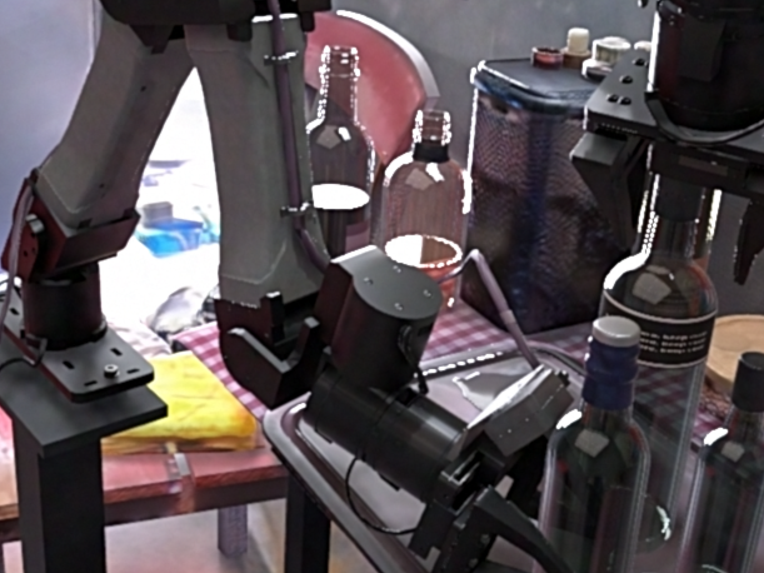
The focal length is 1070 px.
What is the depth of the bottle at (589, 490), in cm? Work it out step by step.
True size ~ 5.9 cm
Endpoints: (542, 483), (643, 499)
Size in the image = sqrt((643 - 542)**2 + (499 - 483)**2) = 102 px
Distance = focal length * true size / size in the image = 1070 * 5.9 / 102 = 61.9 cm
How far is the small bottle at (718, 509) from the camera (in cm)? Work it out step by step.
True size ~ 4.8 cm
Endpoints: (687, 502), (763, 520)
Size in the image = sqrt((763 - 687)**2 + (520 - 502)**2) = 78 px
Distance = focal length * true size / size in the image = 1070 * 4.8 / 78 = 65.8 cm
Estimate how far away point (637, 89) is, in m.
0.515
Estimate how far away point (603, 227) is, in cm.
106.1
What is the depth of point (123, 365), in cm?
86.6
